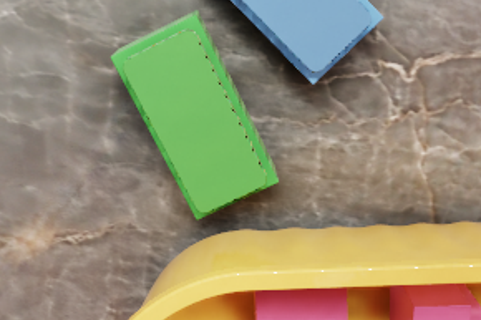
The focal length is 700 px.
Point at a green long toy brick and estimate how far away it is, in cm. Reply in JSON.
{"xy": [213, 166], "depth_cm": 23.5}
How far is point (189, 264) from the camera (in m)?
0.232
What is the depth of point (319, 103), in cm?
25.5
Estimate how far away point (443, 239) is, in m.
0.232
